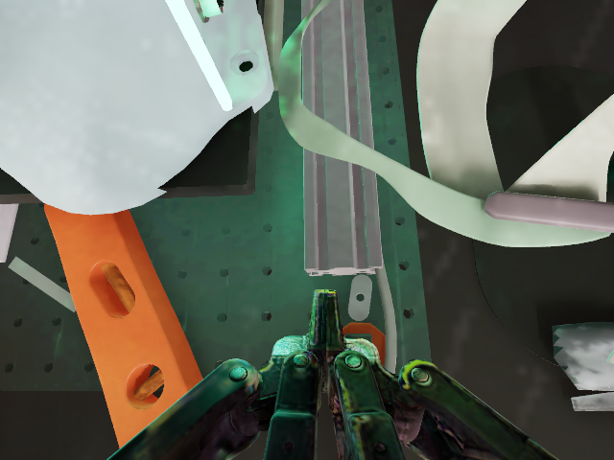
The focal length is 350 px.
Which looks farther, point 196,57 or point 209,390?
point 196,57

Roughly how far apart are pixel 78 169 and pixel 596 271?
0.862ft

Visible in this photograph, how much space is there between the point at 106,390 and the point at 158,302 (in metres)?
0.05

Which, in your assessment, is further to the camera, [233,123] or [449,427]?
[233,123]

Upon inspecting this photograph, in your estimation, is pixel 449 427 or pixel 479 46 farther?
pixel 479 46

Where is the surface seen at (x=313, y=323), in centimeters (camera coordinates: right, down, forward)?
(0.2, 3.5, 13.1)

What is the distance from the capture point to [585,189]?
103mm

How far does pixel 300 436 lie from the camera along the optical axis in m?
0.09

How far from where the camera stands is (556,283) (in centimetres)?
18.5

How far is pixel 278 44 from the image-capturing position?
22.5 centimetres

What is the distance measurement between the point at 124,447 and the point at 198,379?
9.6 cm

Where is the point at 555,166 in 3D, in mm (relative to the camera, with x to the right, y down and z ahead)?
(73, -19, 101)

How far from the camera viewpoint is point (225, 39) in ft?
0.64

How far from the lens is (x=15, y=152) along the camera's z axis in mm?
143

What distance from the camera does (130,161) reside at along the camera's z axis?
0.16 m

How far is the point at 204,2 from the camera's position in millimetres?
164

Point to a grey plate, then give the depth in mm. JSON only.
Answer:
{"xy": [357, 312], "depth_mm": 181}

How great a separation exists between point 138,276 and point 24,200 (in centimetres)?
8.5
